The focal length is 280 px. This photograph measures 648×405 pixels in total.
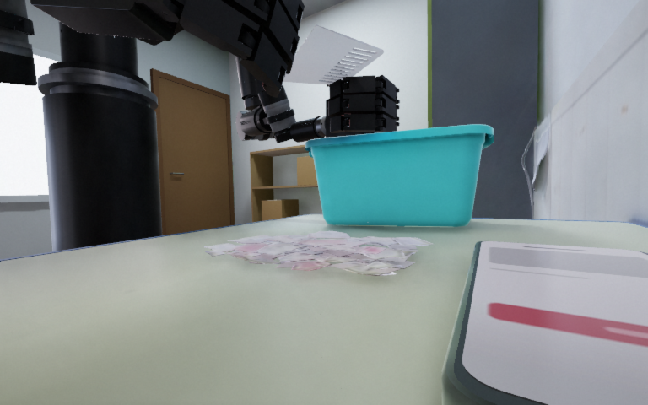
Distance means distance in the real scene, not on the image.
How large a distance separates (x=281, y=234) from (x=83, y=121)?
0.415 meters

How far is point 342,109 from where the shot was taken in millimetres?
497

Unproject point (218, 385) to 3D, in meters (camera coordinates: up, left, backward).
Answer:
(-0.043, 0.025, -0.065)

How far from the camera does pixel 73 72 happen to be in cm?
45.6

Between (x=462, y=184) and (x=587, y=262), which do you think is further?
(x=462, y=184)

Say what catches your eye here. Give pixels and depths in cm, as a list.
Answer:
- white slotted panel (312, 55): 40.4 cm
- teal plastic bin (386, 172): 31.5 cm

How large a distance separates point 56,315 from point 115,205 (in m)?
0.451

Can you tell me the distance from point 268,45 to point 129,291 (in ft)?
0.784

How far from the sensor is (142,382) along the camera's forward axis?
0.067 meters

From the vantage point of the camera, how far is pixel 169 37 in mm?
245

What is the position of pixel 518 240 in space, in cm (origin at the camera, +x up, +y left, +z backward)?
(-3.2, -16.3, -23.2)

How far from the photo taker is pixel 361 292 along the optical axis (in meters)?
0.122

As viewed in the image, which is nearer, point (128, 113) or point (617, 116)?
point (617, 116)

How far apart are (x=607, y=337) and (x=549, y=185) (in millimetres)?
893

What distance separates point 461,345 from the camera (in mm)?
62

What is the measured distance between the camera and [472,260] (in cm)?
13.4

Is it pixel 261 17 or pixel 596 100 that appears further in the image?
pixel 596 100

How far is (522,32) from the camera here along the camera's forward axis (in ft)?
3.461
